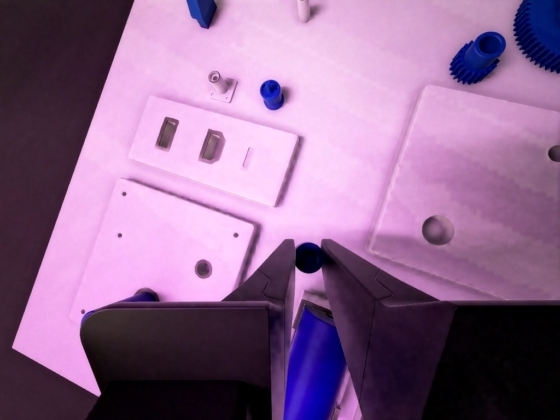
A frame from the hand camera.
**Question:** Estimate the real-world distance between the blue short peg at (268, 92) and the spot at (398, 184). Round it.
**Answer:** 0.10 m.

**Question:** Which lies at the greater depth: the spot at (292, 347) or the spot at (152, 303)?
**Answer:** The spot at (292, 347).

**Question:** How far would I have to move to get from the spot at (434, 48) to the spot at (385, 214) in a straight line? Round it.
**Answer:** 0.11 m.

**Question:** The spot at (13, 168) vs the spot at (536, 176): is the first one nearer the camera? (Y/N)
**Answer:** N.

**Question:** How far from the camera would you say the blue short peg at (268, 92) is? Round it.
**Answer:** 0.16 m.

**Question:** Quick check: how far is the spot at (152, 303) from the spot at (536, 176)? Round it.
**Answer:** 0.19 m.

